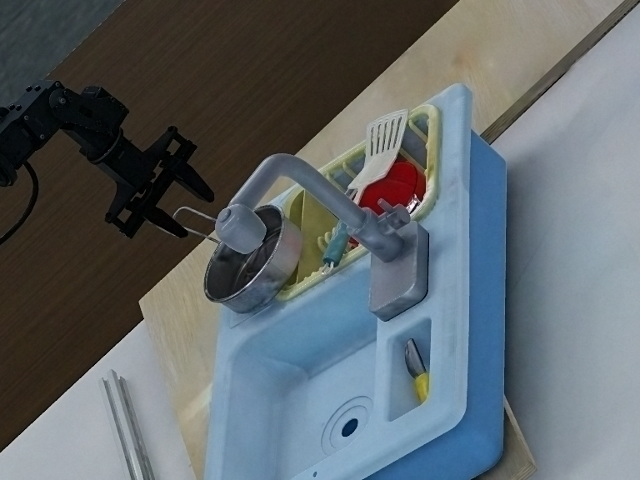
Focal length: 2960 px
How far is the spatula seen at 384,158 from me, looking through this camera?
roughly 251 centimetres
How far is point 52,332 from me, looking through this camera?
roughly 303 centimetres
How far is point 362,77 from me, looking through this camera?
roughly 289 centimetres
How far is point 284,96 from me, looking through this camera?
roughly 298 centimetres
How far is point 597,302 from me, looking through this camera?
roughly 235 centimetres
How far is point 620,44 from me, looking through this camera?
roughly 256 centimetres
